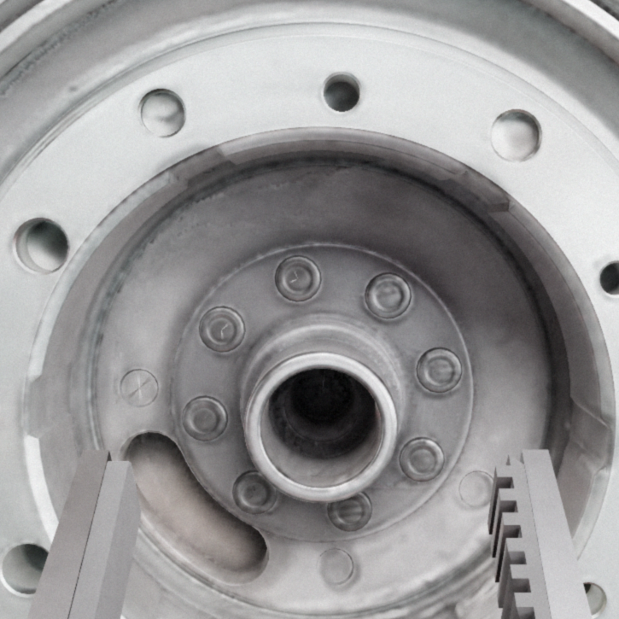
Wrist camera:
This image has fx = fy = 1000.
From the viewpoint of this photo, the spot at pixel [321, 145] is 18.6 cm away.
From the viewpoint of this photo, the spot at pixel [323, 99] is 17.4 cm away.
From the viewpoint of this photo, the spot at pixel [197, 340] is 21.1 cm away.
